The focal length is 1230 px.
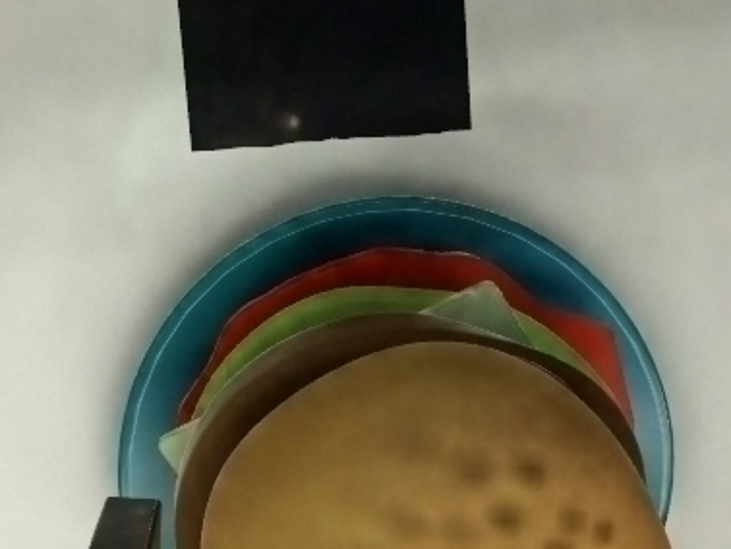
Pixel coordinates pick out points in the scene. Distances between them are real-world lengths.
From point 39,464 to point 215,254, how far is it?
5.2 cm

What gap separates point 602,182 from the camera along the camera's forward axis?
0.23m

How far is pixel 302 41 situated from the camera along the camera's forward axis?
8.39 inches

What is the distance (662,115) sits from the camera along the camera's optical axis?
0.22m

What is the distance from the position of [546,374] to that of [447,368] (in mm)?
15

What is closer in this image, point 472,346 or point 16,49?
point 472,346

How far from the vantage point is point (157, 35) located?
21.0cm

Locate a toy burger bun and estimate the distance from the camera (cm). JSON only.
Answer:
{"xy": [428, 497], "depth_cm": 16.3}

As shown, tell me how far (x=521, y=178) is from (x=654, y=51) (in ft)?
0.10

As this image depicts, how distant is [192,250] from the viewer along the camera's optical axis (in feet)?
0.72

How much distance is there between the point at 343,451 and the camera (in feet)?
0.54

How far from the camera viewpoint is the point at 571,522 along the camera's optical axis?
0.17 meters

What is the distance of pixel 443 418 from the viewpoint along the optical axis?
16.6 cm

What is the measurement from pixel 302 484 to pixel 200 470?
26 millimetres

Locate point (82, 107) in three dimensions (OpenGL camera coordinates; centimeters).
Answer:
(-5.0, 2.9, -21.2)

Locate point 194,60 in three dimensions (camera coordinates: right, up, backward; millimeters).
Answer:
(-30, 37, -212)
